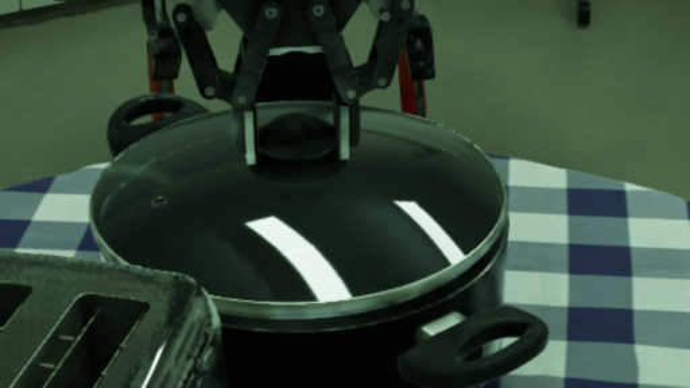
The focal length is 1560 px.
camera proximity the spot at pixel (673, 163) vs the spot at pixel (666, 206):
spot at pixel (666, 206)
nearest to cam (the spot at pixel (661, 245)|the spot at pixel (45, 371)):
spot at pixel (45, 371)
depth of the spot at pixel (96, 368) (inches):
29.4
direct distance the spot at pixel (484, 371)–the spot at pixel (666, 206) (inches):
15.9
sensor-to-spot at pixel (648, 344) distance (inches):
39.2
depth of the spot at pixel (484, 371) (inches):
31.1
